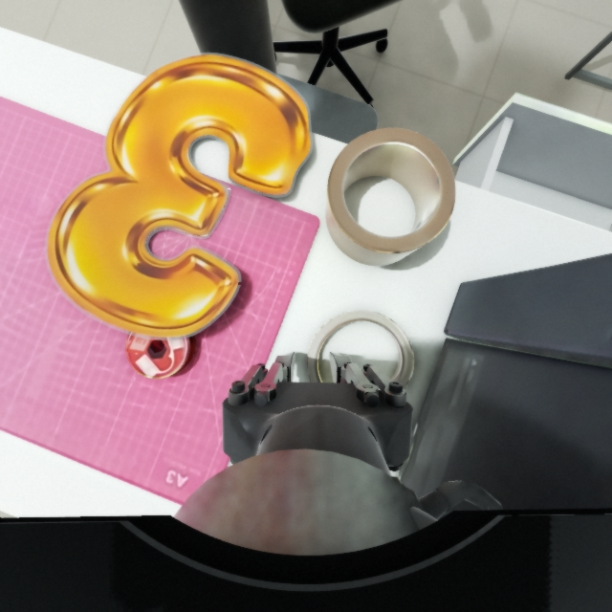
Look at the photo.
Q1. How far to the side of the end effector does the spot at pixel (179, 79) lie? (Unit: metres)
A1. My estimate is 0.132 metres left.

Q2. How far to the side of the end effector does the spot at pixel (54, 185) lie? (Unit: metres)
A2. My estimate is 0.255 metres left.

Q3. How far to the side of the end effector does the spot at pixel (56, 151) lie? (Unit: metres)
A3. My estimate is 0.255 metres left.

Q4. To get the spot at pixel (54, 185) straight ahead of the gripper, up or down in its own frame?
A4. The gripper should go up.

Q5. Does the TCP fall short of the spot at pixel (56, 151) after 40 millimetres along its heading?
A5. no

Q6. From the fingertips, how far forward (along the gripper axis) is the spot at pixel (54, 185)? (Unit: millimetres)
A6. Something like 23 millimetres.

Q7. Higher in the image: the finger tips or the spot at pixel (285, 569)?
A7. In the image, the finger tips appear higher than the spot at pixel (285, 569).

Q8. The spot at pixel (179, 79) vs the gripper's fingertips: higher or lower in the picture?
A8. The spot at pixel (179, 79) is higher in the picture.

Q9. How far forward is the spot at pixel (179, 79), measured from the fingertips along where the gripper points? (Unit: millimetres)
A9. That'd be 35 millimetres.

